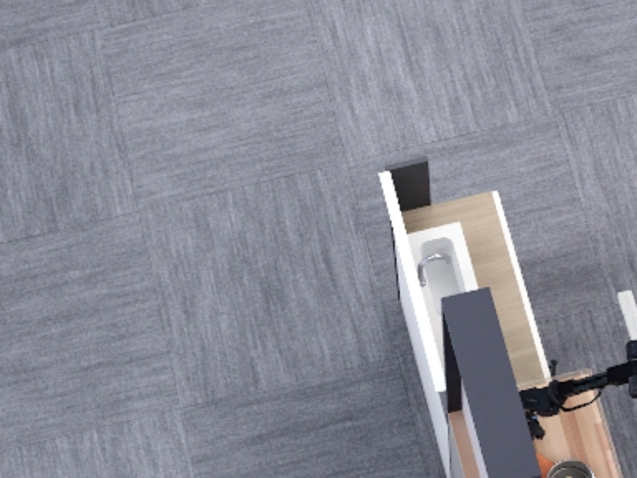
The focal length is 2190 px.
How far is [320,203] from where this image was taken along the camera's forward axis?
5088 millimetres

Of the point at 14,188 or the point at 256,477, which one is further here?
the point at 14,188

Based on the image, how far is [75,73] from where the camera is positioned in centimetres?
526.9

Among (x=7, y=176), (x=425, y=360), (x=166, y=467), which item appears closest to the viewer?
(x=425, y=360)

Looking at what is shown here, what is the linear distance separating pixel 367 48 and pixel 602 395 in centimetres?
102.8

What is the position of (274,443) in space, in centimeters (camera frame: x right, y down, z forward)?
(-9.8, 45.5, 486.6)

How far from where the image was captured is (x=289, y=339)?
16.276 feet

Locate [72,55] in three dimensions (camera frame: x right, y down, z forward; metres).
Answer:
(-0.594, -0.442, 5.289)

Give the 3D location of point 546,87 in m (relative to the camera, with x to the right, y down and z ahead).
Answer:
(0.539, -0.358, 5.165)

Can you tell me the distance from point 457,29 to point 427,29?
0.235ft

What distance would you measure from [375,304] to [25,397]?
81.9 cm

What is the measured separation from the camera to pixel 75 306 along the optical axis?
16.504ft

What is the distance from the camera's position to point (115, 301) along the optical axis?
5028mm

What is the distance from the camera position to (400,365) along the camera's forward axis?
4917 millimetres

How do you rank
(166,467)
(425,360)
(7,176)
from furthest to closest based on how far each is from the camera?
(7,176) → (166,467) → (425,360)

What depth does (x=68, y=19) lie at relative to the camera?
533.0cm

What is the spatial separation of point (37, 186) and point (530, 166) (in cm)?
115.6

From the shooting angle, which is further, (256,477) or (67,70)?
(67,70)

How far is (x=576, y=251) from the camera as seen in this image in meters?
5.00

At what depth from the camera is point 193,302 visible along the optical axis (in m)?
5.01

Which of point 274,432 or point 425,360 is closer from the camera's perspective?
point 425,360

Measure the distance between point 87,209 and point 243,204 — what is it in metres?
0.37

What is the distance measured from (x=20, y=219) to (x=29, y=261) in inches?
4.28
